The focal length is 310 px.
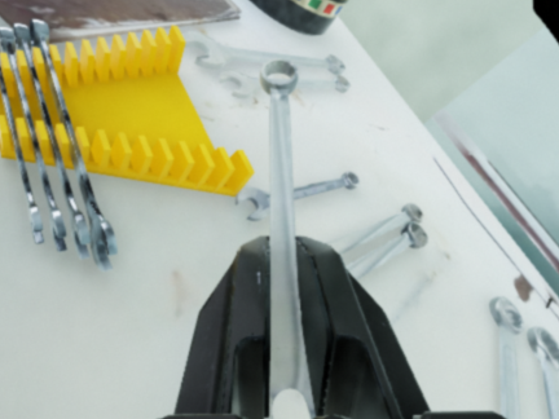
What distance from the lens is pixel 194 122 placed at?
188 mm

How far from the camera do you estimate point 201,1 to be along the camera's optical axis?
10.17 inches

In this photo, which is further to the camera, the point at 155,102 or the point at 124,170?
the point at 155,102

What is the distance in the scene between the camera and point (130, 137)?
15.8 centimetres

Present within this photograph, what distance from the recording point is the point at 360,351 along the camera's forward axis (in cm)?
5.9

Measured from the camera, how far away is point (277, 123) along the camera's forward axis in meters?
0.13

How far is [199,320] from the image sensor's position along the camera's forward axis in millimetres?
69

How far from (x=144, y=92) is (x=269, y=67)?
0.279 ft

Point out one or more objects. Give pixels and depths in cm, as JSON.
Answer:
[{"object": "yellow wrench organizer", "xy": [113, 133], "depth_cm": 15.3}, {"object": "silver wrench", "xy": [105, 238], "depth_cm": 11.2}]

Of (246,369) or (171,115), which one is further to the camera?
(171,115)

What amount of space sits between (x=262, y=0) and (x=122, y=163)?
0.912 ft

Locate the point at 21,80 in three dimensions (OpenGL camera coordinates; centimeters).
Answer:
(-11.4, 5.7, -13.0)

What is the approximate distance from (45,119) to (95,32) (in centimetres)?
8.3

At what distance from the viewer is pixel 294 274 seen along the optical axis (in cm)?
10.4

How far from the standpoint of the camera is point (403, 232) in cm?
24.8

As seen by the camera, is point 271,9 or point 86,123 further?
point 271,9

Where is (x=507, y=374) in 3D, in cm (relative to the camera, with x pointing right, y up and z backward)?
(15.3, -11.0, -22.2)

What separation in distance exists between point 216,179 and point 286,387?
10.5 cm
